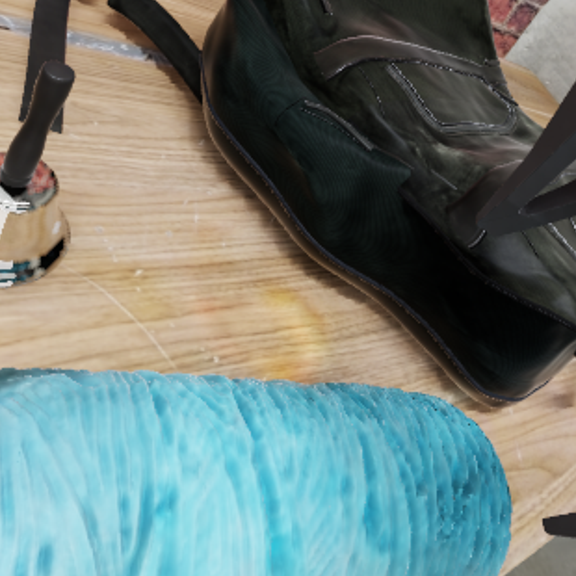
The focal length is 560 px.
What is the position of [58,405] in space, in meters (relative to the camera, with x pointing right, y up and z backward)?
(-0.073, -0.033, -0.216)

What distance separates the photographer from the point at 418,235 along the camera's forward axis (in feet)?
1.277

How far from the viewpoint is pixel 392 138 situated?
1.240ft

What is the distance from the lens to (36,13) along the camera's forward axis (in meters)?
0.443

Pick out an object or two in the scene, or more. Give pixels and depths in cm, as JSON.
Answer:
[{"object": "black backpack", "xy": [329, 142], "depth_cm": 37.2}, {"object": "turquoise cylinder", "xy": [283, 495], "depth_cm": 23.3}]

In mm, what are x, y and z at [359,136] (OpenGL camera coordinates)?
(53, 111, -375)

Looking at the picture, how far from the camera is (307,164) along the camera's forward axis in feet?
1.244

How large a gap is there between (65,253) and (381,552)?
237 millimetres

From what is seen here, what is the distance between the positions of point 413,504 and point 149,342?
177 mm

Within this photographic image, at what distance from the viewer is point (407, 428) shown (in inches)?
11.10

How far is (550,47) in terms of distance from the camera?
1103 millimetres

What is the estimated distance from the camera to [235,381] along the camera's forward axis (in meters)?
0.279

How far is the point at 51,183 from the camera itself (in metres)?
0.319
